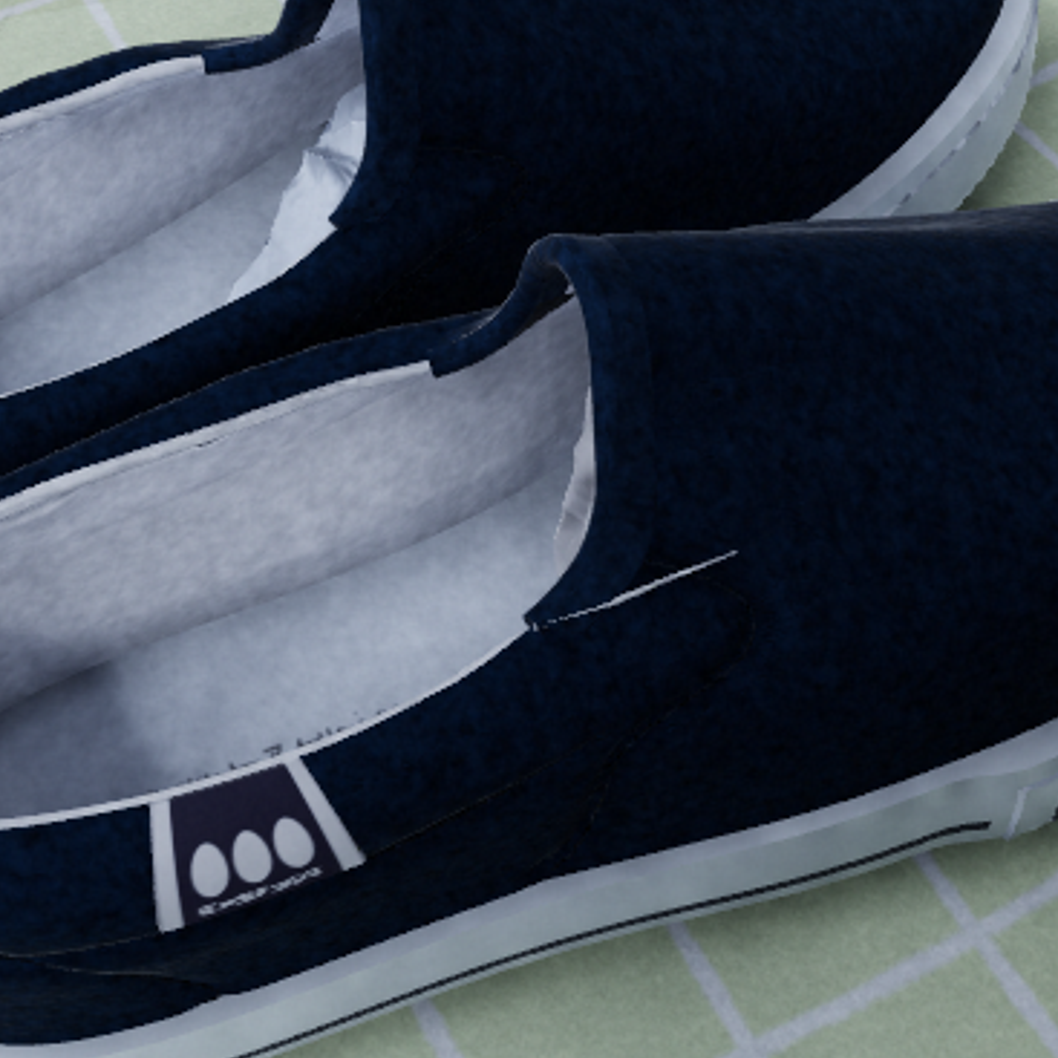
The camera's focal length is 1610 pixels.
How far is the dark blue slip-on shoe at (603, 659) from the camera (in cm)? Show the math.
Real size ≈ 9.3 cm
Edge pixels: (498, 305), (681, 919)
Apparent size = √((681 - 498)² + (919 - 305)²) = 641 px
Depth = focal length × real size / apparent size = 1610 × 9.3 / 641 = 23.4 cm
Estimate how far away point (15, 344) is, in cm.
29.0
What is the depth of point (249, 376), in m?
0.228
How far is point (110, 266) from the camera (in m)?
0.298
